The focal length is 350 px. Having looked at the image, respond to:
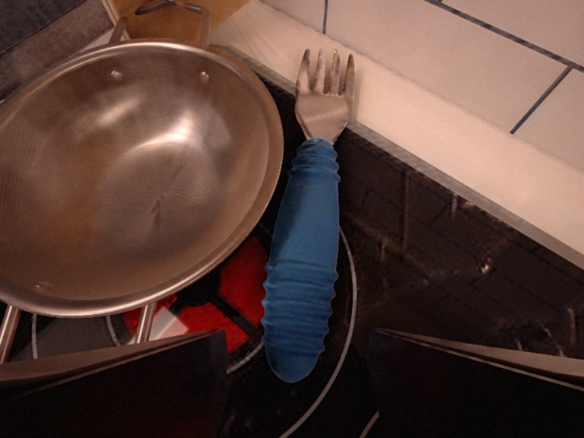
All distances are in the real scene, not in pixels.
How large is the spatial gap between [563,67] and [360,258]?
0.306 ft

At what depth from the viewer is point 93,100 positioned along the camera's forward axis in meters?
0.133

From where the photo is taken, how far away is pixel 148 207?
129mm

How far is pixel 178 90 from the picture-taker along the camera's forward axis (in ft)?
0.451

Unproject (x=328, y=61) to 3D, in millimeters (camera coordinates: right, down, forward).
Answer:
(18, -75, 165)

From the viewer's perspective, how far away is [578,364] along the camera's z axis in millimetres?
35

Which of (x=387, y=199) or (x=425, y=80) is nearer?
(x=387, y=199)

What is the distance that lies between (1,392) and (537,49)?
15.5cm

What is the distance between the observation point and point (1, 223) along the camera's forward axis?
0.107 meters

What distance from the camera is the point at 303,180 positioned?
11.6cm

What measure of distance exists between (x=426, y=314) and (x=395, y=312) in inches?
0.40

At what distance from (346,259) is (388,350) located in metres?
0.050

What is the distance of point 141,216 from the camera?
128 millimetres

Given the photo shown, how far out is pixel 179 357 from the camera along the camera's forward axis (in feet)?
0.180

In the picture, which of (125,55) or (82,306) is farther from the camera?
(125,55)

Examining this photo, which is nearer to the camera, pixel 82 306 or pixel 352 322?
pixel 82 306

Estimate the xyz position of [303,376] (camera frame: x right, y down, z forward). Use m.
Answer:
(0.003, 0.045, 0.099)
